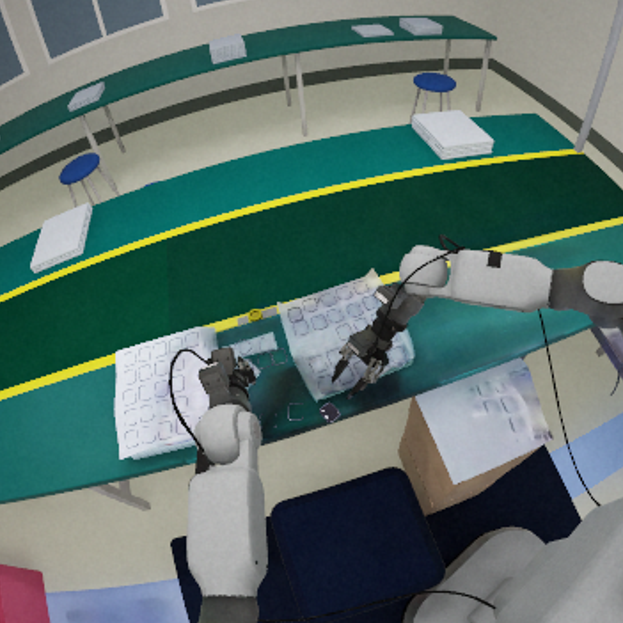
Find the distance between the spot at (263, 208) and the spot at (449, 190). (in feet) Use a full sentence.
=> The direct distance between the spot at (263, 208) and the spot at (449, 190) works out to 2.2 feet.
Based on this photo, what's the distance between the spot at (481, 229) and the spot at (471, 176) in feet? Use a full sentence.
=> The distance of the spot at (481, 229) from the spot at (471, 176) is about 1.0 feet.
Please tell me the depth of the spot at (508, 529) as seen from the camera. (in feet) Use a full sentence.
=> The spot at (508, 529) is at a depth of 3.7 feet.
The spot at (128, 272) or the spot at (59, 371), farther from camera? Use a full sentence.
=> Comparing how far the spot at (128, 272) and the spot at (59, 371) are from the camera, the farther is the spot at (128, 272).
